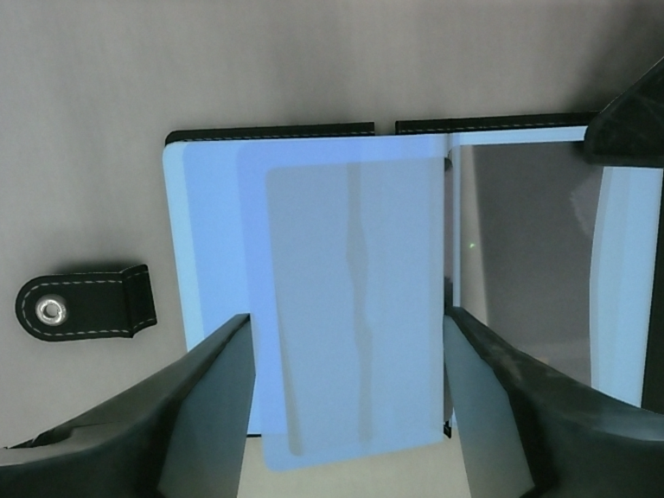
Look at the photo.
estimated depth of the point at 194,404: 3.8 in
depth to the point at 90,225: 6.4 in
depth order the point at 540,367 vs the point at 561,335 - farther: The point at 561,335
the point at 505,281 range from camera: 5.9 in
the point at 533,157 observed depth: 5.6 in
